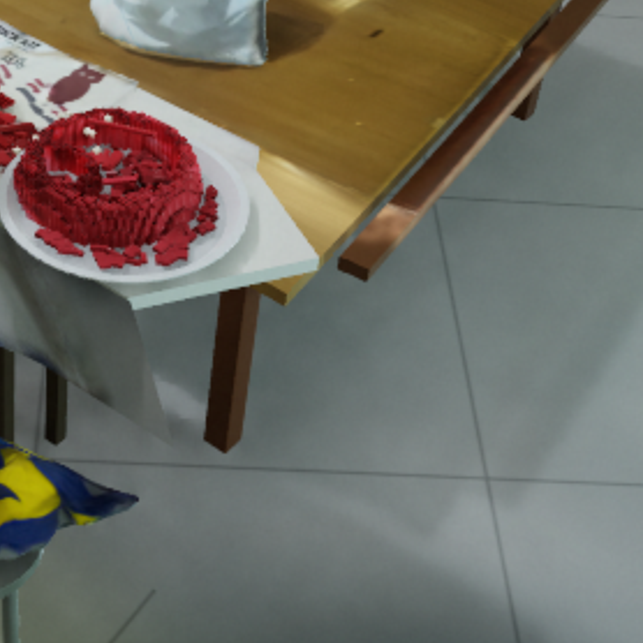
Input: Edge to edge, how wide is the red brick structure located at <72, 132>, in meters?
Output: 0.27 meters
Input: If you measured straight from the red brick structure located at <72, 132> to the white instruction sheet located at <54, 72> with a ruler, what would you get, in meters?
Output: 0.21 meters
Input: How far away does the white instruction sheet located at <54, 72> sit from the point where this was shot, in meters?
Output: 2.54 meters
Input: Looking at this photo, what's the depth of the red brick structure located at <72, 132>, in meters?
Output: 2.36 meters
